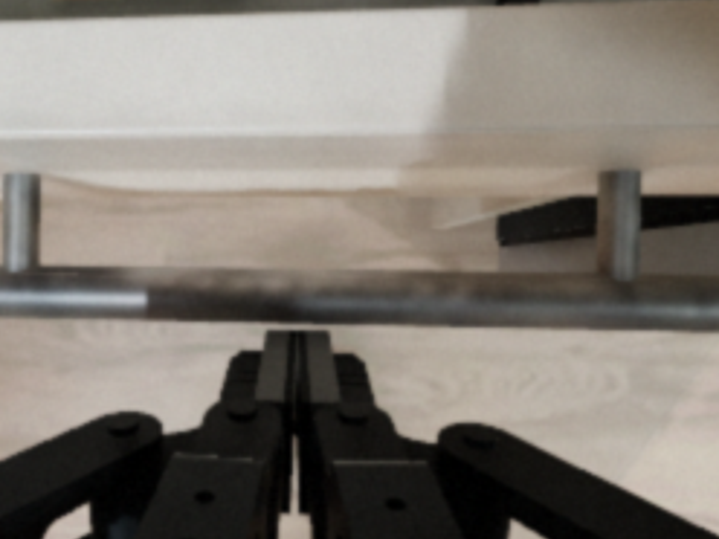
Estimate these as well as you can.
- estimated depth of pixel (500,320) (cm): 15
- pixel (523,488) depth estimate (cm): 10
- nearest to cam (pixel (668,131)|pixel (636,482)): pixel (668,131)
- estimated depth of pixel (163,82) (cm): 11
- pixel (523,488) to pixel (500,320) straight line (cm): 6
- Distance (pixel (485,447), pixel (39,465)) (cm): 6
- 3D distance between pixel (668,131) and pixel (636,482) (cm): 93
- camera depth of pixel (39,465) (cm): 9
